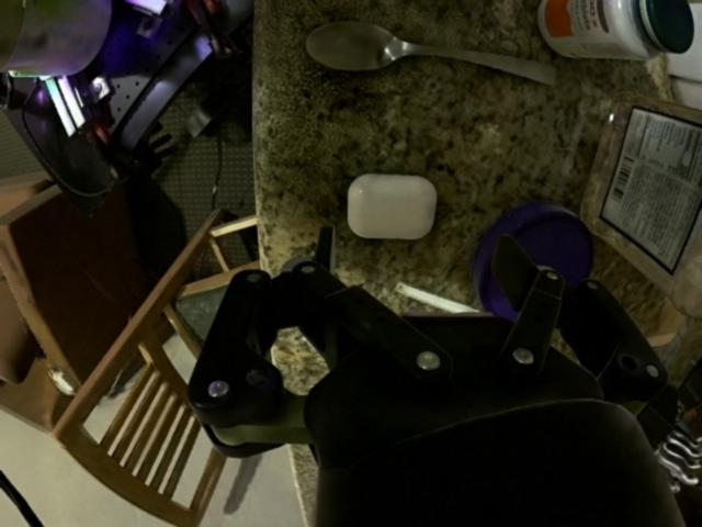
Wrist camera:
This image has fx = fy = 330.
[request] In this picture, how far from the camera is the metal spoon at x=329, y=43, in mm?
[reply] 168
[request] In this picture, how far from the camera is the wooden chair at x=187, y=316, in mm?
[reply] 727
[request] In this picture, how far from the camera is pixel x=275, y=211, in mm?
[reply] 236
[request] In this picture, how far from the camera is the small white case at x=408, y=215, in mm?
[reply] 215
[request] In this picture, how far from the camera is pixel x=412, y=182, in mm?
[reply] 208
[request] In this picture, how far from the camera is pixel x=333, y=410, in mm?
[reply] 69
